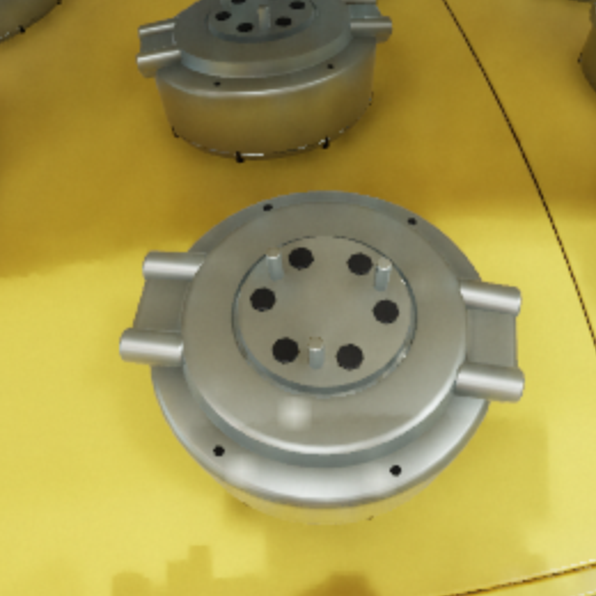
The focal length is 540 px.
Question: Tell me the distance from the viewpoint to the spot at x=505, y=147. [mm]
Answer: 222 mm

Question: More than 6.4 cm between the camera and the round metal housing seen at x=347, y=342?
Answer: yes

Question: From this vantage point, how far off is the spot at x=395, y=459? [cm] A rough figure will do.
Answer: 12 cm

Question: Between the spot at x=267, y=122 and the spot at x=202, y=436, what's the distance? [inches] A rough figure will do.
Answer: 5 in

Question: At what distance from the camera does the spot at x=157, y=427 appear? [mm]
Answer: 165 mm

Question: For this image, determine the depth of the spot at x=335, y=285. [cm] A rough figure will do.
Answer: 13 cm

